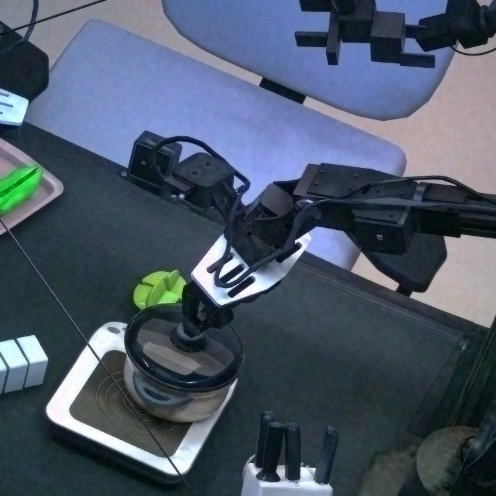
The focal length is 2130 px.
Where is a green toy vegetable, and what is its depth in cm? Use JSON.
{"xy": [12, 200], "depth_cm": 231.5}
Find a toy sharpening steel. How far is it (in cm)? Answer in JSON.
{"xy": [269, 455], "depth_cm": 194.9}
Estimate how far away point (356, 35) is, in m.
2.42
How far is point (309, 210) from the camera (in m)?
1.90
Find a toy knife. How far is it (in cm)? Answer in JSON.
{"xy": [319, 478], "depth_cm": 196.5}
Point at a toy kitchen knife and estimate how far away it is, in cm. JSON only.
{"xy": [294, 453], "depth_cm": 195.5}
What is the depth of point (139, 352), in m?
2.08
